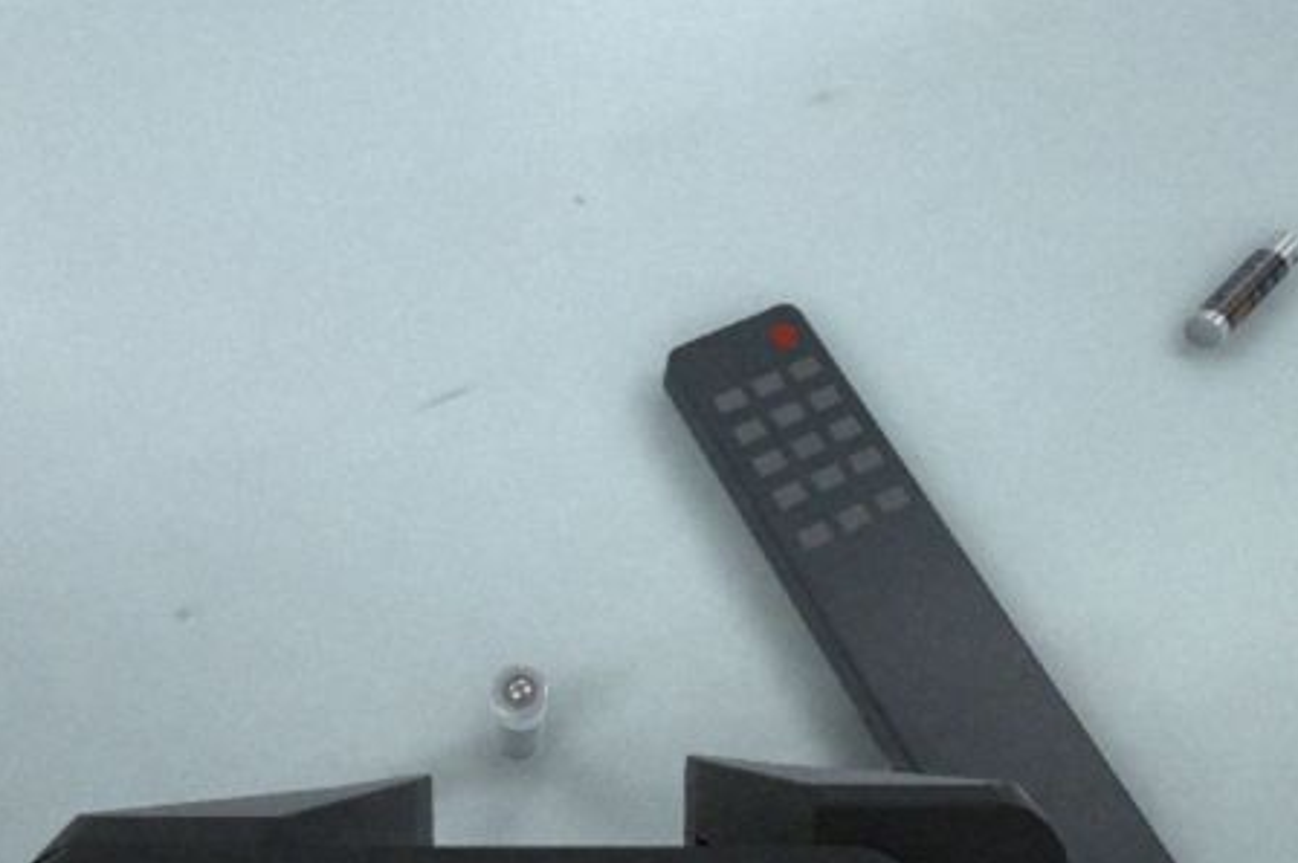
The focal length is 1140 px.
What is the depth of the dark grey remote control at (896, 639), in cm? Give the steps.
Real size ≈ 4.0 cm
Edge pixels: (837, 679), (984, 580)
Size in pixels = √((984 - 837)² + (679 - 580)²) = 177 px
Distance from the camera = focal length · real size / size in pixels = 1140 · 4.0 / 177 = 25.8 cm
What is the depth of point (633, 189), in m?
0.316
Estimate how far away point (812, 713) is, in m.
0.252
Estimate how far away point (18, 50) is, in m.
0.326
